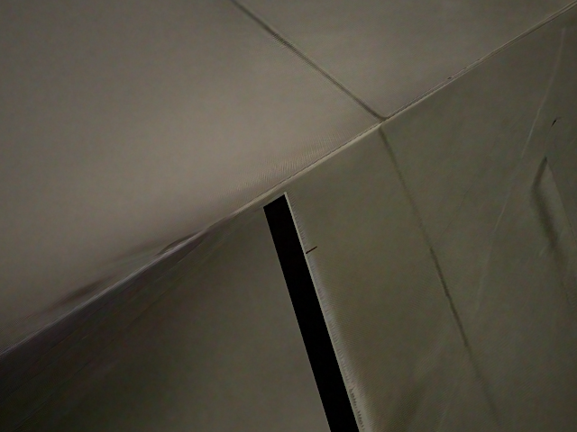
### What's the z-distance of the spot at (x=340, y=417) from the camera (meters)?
The camera's distance to the spot at (x=340, y=417) comes out to 2.27 m.

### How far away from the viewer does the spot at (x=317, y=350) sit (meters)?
The camera depth at the spot at (x=317, y=350) is 2.32 m.

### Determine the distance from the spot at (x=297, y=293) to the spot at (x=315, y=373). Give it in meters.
Between the spot at (x=297, y=293) and the spot at (x=315, y=373), the distance is 0.11 m.

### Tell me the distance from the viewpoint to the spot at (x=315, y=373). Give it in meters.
The range from the camera to the spot at (x=315, y=373) is 2.31 m.

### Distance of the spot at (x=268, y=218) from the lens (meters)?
The estimated depth of the spot at (x=268, y=218) from the camera is 2.45 m.

